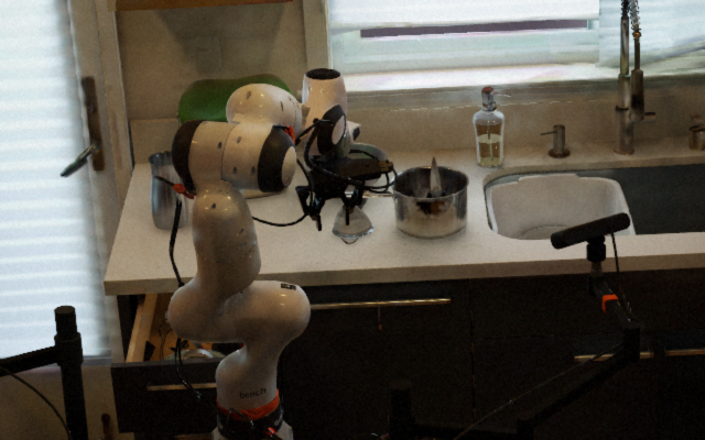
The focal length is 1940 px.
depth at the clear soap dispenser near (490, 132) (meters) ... 4.49
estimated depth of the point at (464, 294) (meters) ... 4.15
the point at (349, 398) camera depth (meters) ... 4.26
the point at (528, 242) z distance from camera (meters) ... 4.18
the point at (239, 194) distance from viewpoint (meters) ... 3.30
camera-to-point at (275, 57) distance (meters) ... 4.59
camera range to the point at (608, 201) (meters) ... 4.53
